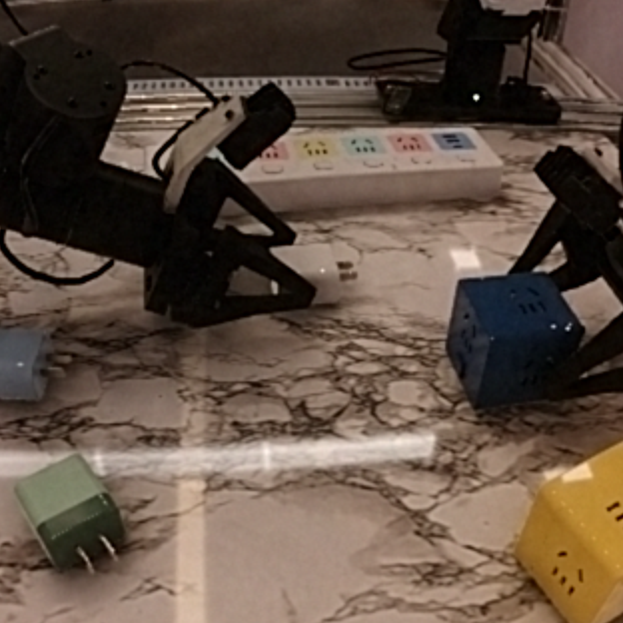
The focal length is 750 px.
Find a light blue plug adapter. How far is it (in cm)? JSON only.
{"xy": [10, 370], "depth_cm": 39.9}
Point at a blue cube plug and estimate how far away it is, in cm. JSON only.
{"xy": [530, 334], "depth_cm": 40.7}
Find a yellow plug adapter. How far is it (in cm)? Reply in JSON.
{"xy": [574, 532], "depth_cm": 30.4}
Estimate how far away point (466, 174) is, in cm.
62.3
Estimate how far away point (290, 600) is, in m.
0.33
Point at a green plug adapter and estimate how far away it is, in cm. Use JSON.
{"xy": [76, 524], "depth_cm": 32.1}
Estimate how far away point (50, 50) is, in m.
0.36
